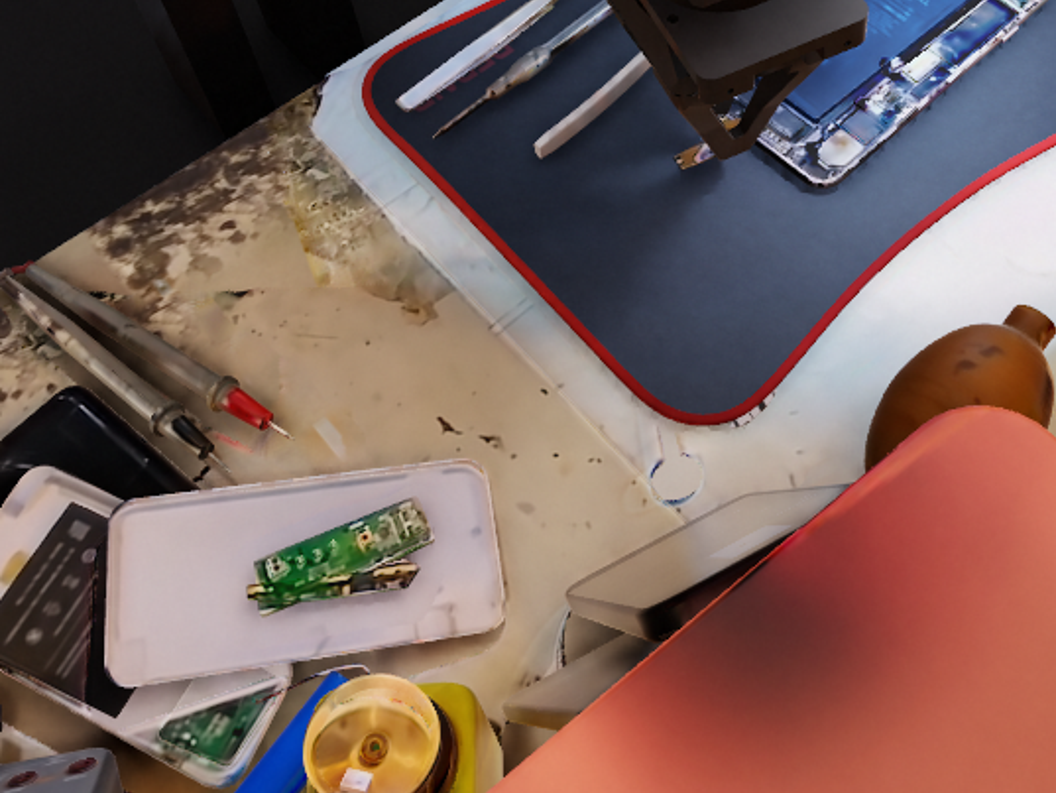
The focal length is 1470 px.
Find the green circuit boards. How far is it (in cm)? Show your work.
Pixel: (325, 555)
Edges: (257, 603), (432, 533)
Apparent size = sqrt((432 - 257)^2 + (603 - 533)^2) = 188 px
Actual size: about 6.5 cm
Distance = focal length * actual size / apparent size = 1470 * 6.5 / 188 = 50.8 cm
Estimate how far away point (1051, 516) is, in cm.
31.0
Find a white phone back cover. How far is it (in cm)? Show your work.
Pixel: (185, 542)
Edges: (106, 596), (497, 543)
Apparent size = sqrt((497 - 106)^2 + (596 - 543)^2) = 395 px
Actual size: about 13.7 cm
Distance = focal length * actual size / apparent size = 1470 * 13.7 / 395 = 51.0 cm
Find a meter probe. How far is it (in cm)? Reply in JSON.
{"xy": [61, 331], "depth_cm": 58.1}
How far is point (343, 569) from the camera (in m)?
0.522
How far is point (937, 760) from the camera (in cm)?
28.6
